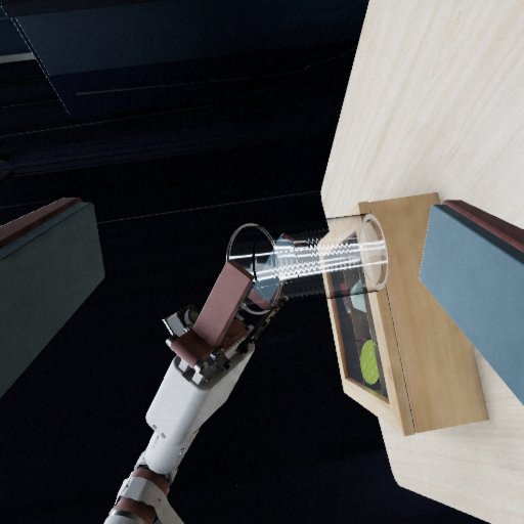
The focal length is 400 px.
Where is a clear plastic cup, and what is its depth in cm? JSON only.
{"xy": [285, 269], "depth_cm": 25.4}
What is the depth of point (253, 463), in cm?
171.7
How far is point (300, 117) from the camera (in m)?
1.872
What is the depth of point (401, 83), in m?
0.454
